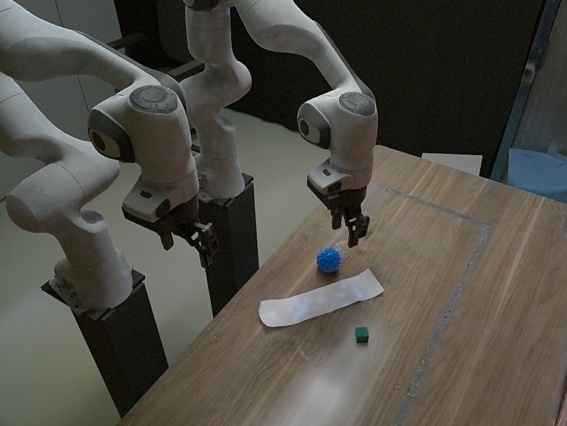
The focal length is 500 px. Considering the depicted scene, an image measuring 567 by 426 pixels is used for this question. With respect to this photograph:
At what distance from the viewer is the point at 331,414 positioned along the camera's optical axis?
102.3cm

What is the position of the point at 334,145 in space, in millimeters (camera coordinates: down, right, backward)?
(-132, 99, -983)

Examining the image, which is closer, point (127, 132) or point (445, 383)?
point (127, 132)

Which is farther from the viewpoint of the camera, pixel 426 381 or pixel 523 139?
pixel 523 139

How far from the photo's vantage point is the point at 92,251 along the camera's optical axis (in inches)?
44.33

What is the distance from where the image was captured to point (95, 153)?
1070mm

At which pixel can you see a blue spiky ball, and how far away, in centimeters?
[329,259], 127.8 centimeters

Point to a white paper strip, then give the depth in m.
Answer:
[347,293], 1.259 m

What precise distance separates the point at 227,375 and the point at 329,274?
38.0cm

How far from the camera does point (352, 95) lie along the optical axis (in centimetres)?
95.3

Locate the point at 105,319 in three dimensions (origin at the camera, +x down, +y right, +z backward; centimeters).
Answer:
(25.9, -43.3, -121.5)

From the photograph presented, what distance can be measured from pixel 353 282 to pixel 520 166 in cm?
165.7

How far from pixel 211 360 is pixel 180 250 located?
1549 millimetres

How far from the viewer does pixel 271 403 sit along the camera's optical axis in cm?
104.4

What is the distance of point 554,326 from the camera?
118.2cm

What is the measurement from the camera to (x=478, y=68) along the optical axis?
101.27 inches

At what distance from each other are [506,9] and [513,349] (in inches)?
71.64

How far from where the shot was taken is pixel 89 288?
3.894ft

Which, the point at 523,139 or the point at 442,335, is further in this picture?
the point at 523,139
